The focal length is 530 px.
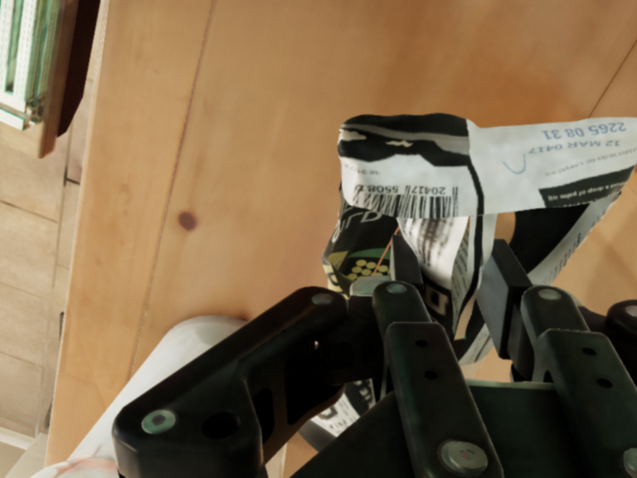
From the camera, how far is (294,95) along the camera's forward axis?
0.44m

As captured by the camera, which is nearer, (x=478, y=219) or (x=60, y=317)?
(x=478, y=219)

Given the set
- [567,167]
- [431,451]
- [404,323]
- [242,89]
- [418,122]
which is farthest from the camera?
[242,89]

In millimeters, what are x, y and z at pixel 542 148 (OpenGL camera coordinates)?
(65, 26, -150)

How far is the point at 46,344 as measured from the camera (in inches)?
73.70

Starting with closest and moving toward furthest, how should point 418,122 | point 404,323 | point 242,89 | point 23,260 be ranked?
point 404,323
point 418,122
point 242,89
point 23,260

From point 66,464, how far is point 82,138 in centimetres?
126.2

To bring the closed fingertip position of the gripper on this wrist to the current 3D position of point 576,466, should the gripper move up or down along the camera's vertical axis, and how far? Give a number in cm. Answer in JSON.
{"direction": "down", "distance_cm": 2.6}

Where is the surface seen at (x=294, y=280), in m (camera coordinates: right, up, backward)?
(-0.024, -0.041, -0.526)

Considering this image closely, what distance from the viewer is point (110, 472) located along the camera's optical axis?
371mm

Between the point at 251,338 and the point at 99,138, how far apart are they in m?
0.43

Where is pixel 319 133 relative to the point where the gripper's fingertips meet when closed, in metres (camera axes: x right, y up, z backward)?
(-0.040, 0.098, -0.279)

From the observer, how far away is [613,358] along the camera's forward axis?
0.09 meters

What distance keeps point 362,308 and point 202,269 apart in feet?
1.40

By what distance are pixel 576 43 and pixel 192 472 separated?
1.363 ft

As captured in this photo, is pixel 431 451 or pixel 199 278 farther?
pixel 199 278

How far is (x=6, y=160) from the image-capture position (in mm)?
1545

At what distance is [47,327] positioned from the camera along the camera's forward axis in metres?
1.83

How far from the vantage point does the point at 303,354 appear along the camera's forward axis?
0.13m

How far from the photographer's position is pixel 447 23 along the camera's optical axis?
394 mm

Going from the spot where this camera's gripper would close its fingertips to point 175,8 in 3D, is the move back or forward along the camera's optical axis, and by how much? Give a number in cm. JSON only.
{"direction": "forward", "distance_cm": 24.8}

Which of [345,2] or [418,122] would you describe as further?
[345,2]

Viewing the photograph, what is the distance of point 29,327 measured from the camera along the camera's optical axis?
1846mm

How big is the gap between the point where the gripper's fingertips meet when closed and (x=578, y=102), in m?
0.31

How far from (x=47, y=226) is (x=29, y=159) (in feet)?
0.69

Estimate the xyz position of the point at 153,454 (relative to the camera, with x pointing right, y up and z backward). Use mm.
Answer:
(-25, -32, -81)

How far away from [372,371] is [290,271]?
398mm
